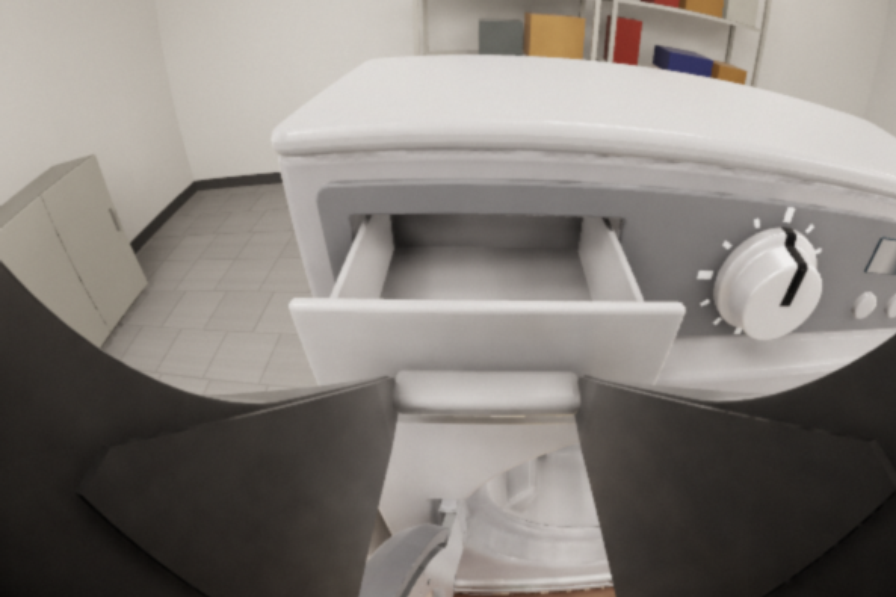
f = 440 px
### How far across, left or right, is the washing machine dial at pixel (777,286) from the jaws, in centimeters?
right 10.5 cm

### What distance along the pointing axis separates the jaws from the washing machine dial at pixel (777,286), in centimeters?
about 3.2 cm

